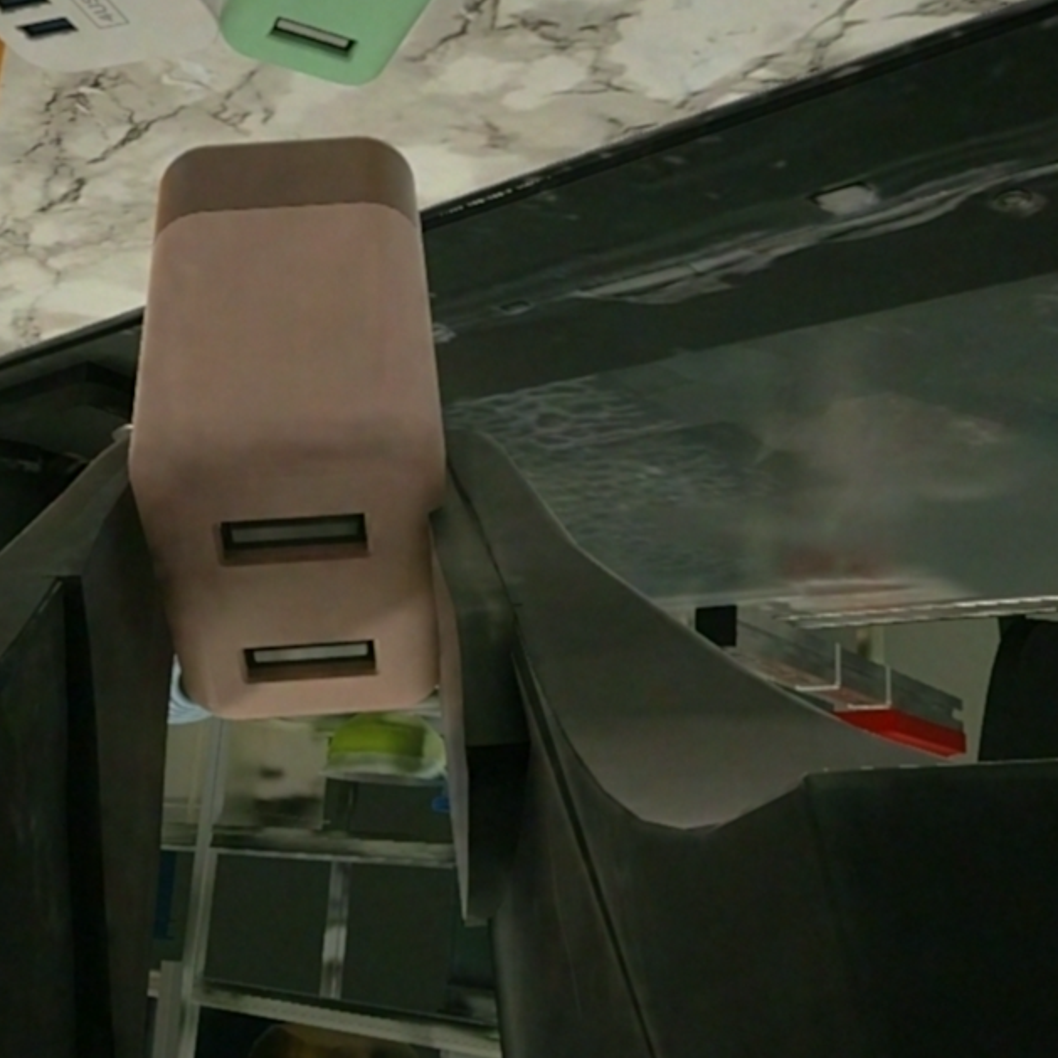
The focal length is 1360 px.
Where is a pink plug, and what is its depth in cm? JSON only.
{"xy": [301, 571], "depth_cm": 12.0}
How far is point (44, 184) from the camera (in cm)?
41.2
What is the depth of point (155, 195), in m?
0.41
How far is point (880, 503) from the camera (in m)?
0.65
